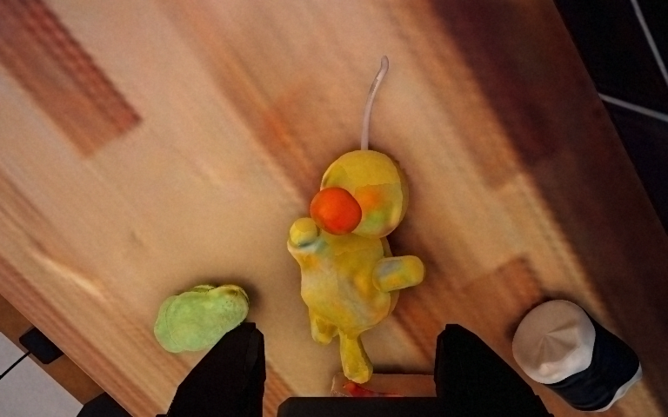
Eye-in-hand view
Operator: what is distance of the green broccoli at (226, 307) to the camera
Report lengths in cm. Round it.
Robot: 18 cm
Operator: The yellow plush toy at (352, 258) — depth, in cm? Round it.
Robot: 16 cm
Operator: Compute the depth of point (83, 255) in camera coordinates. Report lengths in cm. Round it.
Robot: 20 cm
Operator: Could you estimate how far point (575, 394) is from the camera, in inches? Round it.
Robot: 7 in
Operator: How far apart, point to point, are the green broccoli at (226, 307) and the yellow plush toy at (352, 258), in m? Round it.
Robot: 0.06 m
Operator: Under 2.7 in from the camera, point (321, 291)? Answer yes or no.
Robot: no
